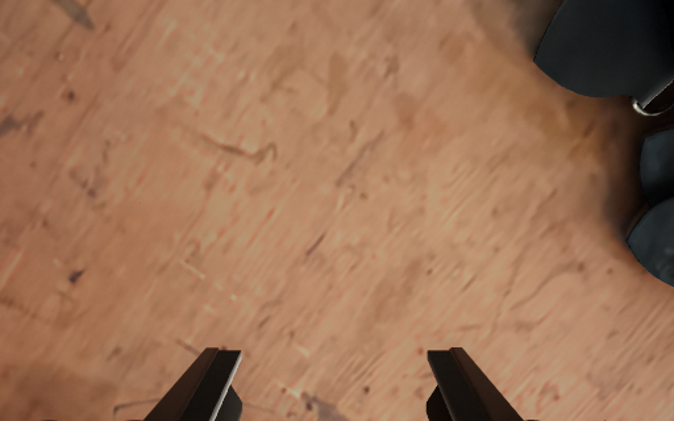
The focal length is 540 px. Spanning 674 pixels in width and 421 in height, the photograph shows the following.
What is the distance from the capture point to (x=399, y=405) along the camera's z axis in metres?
0.21

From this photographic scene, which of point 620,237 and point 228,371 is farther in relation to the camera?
point 620,237

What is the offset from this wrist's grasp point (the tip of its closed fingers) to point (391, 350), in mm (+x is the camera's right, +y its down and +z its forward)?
(22, -1, 25)

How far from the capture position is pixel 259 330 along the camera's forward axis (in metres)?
0.21

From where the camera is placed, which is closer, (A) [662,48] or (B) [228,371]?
(B) [228,371]

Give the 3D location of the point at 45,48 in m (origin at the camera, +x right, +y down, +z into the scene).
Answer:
(-0.106, -0.059, 0.195)

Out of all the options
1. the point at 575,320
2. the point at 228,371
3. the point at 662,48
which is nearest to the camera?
the point at 228,371

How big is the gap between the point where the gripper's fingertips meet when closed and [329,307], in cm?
2.9

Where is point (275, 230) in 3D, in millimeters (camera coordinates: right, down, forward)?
(-23, 8, 205)

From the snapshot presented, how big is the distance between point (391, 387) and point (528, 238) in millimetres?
80

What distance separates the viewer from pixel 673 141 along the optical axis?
20.1 centimetres

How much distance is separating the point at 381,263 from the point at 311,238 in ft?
0.09

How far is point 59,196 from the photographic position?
201 millimetres

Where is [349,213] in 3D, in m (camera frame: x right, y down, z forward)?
(0.005, 0.001, 0.205)

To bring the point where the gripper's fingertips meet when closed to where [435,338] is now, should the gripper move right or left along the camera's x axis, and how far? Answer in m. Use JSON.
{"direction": "right", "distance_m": 0.040}

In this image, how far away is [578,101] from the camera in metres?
0.20

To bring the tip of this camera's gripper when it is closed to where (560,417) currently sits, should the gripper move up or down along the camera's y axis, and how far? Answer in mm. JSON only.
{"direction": "down", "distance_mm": 28}

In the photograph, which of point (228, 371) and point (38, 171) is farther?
point (38, 171)

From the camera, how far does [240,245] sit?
0.20 metres

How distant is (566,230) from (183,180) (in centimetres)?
14.9

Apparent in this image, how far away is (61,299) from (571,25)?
21.7 centimetres

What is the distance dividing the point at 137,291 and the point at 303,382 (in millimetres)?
73

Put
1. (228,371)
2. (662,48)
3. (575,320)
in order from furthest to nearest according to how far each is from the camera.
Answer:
(575,320), (662,48), (228,371)

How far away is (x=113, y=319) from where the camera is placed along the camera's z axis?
20.6 cm

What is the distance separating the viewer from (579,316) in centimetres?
21.3

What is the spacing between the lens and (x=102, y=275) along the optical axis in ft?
0.67

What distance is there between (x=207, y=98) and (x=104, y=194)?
0.174ft
